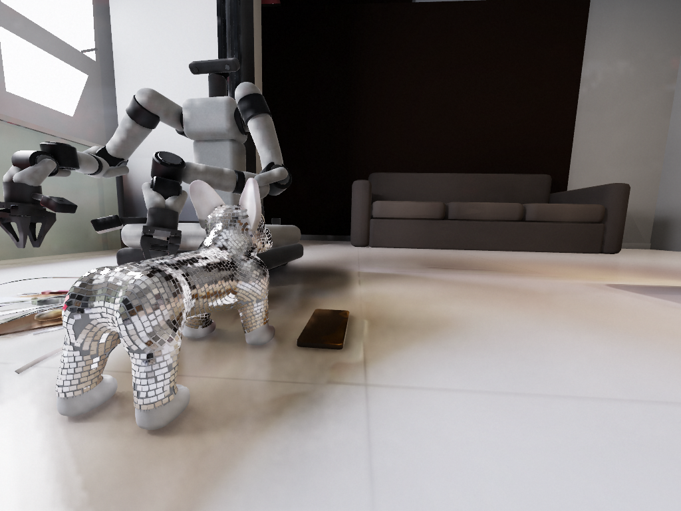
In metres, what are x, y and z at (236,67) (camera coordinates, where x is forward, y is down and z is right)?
(0.876, -0.648, -0.359)

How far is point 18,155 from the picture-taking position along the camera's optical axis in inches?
22.84

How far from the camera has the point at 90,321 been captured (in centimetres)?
23.0

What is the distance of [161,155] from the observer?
57.5 cm

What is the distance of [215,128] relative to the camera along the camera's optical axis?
858 millimetres

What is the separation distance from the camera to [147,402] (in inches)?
8.65

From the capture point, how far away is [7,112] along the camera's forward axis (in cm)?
123.7

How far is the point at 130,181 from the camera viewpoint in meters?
1.691

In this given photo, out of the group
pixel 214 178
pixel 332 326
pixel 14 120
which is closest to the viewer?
pixel 332 326

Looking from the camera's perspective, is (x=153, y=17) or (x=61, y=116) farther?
(x=153, y=17)

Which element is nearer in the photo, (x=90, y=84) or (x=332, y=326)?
(x=332, y=326)

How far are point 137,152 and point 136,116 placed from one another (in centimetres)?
110.1

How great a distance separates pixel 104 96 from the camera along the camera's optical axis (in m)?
1.699

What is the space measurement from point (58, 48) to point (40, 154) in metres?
1.543

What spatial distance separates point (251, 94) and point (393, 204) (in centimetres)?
164.0

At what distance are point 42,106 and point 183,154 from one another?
666 millimetres

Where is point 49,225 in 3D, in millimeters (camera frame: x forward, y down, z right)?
(615, -72, -704)
